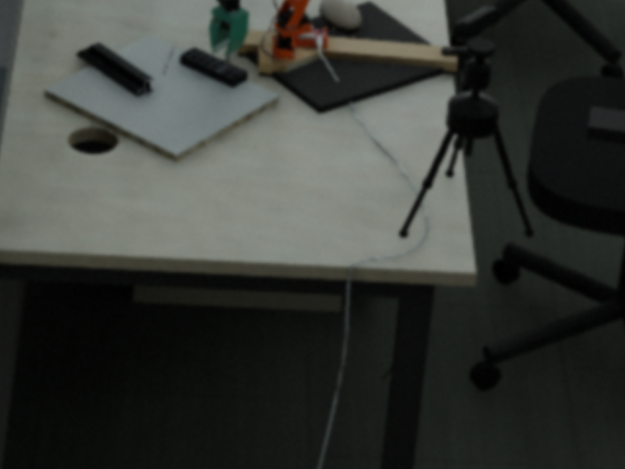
A string stretched from the black profile seen at (119, 69) to the mouse seen at (343, 10) would measure 0.44 metres.
The depth gap between the black profile seen at (119, 69) and the farther spot at (466, 292) is 0.90 metres.
From the viewpoint of this photo, the mouse seen at (343, 10) is 4.59 metres away.
The vector from the spot at (147, 30) to the black slotted holder seen at (236, 74) has a length of 0.25 metres.
